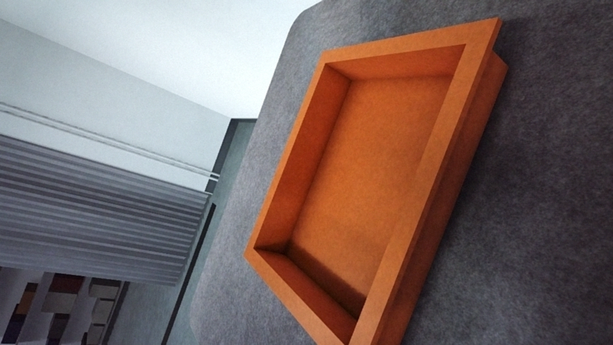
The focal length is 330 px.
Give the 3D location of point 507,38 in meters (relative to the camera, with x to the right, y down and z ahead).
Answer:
(0.209, -0.139, 0.347)

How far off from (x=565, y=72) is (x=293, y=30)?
25.00 inches

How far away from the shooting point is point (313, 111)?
515 mm

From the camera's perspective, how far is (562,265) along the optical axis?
25.3 centimetres

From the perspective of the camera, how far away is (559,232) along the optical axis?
0.854 feet

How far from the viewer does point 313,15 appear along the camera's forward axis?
746 mm

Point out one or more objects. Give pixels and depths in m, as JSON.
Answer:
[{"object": "orange container", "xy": [349, 187], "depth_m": 0.464}]

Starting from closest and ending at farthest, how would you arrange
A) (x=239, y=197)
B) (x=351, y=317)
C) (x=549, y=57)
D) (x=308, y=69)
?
(x=549, y=57)
(x=351, y=317)
(x=308, y=69)
(x=239, y=197)

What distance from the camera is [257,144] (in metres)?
0.774

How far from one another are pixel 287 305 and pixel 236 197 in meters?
0.412

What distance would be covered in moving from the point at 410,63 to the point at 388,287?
25.7cm

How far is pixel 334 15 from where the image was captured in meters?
0.667

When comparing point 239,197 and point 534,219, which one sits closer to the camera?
point 534,219

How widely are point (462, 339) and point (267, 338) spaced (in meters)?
0.317

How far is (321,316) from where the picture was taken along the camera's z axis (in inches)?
14.09

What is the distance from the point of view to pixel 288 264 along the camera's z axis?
0.497 m

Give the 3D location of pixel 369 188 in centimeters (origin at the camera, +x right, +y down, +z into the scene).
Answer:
(8.1, 2.1, 43.4)

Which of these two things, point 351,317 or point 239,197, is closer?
point 351,317
